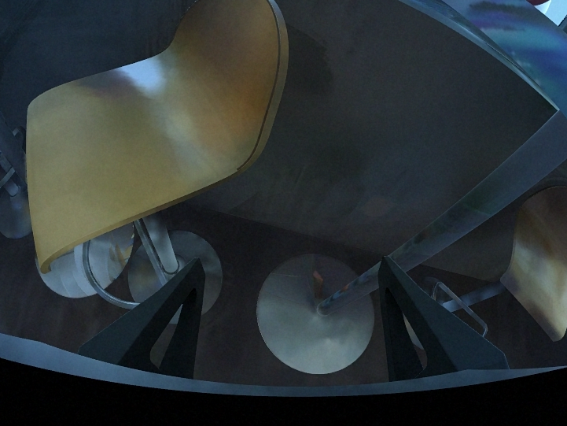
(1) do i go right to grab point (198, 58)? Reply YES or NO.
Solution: NO.
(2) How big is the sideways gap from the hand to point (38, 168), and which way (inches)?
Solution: 14.3 in to the left, more or less.
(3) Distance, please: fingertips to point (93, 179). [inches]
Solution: 12.6 in from the fingertips.
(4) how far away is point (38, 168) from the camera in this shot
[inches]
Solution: 10.9 in.
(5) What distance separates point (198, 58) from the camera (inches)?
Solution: Roughly 16.2 in from the viewpoint.
